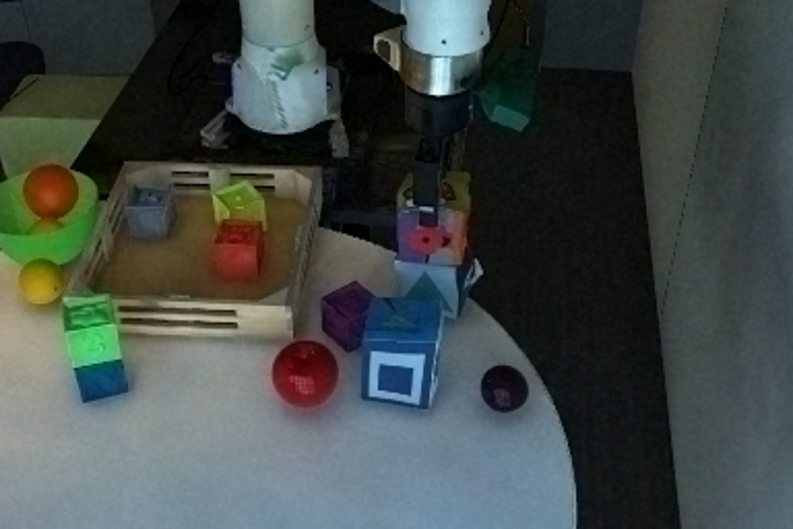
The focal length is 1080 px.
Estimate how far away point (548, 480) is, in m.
1.126
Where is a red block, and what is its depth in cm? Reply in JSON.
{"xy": [236, 261], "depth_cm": 138.0}
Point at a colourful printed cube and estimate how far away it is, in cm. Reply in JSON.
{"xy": [445, 246], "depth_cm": 125.5}
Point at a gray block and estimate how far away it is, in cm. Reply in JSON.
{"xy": [151, 213], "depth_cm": 143.8}
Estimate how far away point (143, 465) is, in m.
1.158
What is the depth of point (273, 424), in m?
1.199
